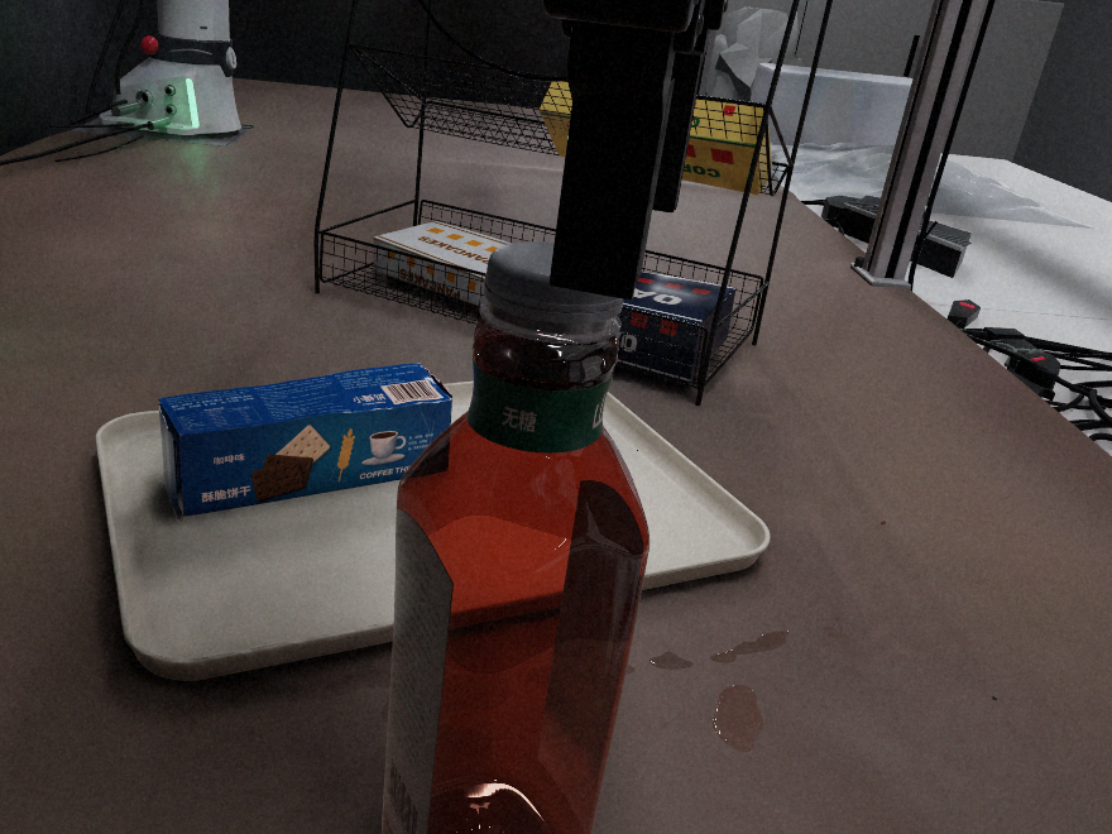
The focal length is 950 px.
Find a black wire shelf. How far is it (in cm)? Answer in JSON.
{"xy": [351, 48], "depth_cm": 87.8}
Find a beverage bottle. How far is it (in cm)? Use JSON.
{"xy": [518, 746], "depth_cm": 29.9}
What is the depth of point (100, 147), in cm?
142.6
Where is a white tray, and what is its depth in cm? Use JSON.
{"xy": [188, 574], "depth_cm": 51.4}
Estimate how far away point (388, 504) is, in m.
0.596
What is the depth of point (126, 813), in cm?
37.8
